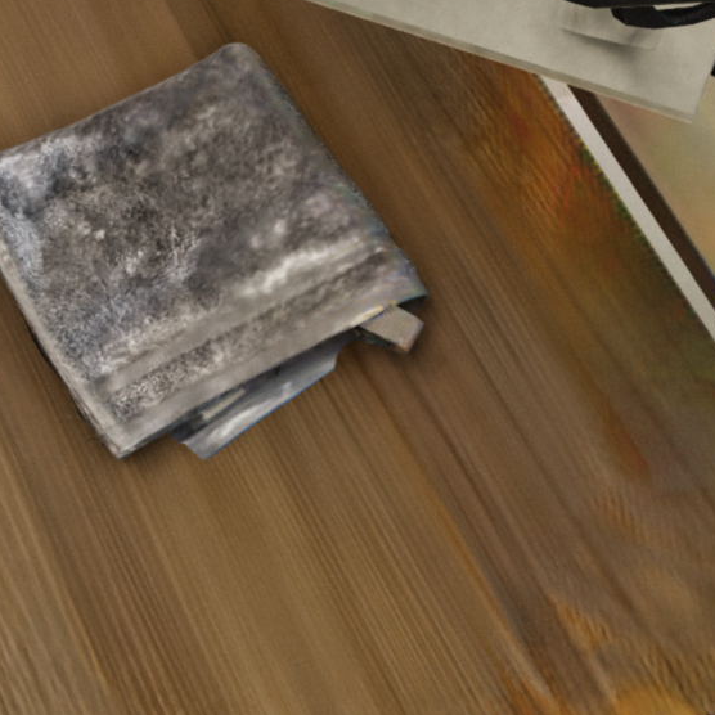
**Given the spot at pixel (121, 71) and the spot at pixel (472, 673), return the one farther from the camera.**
The spot at pixel (121, 71) is further away.

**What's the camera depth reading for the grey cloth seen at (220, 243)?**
Maybe 27.2 inches.

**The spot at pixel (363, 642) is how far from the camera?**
25.5 inches.

